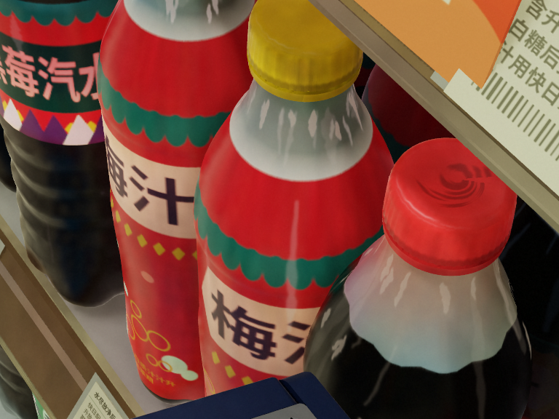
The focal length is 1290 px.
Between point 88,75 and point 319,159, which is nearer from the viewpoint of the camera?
point 319,159

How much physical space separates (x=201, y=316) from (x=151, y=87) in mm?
76

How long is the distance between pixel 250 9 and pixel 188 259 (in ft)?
0.315

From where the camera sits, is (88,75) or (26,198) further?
(26,198)

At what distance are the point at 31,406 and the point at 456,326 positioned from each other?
0.652m

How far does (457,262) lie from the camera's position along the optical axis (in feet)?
0.933

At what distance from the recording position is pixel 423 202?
0.919 feet

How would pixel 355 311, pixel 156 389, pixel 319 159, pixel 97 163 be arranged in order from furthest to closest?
pixel 156 389 > pixel 97 163 > pixel 319 159 > pixel 355 311

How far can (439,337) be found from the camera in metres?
0.302

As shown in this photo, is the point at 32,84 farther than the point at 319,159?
Yes

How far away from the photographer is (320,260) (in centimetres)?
35.0

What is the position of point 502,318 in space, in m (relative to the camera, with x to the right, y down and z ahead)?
(0.054, 0.026, 0.311)

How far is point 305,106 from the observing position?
0.326 metres

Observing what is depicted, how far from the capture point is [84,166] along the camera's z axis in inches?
18.74

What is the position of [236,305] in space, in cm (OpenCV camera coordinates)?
(-1.2, 2.8, 37.3)

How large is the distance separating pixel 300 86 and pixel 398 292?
0.057 m

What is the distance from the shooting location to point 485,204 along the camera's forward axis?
28.0 centimetres

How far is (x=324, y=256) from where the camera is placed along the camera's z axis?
35.0 centimetres

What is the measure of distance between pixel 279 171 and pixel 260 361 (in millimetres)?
77

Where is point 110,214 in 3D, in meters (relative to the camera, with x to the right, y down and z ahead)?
(-0.065, 0.002, 0.500)

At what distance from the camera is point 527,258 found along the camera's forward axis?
343 millimetres

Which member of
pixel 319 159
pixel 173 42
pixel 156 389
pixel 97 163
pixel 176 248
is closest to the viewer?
pixel 319 159
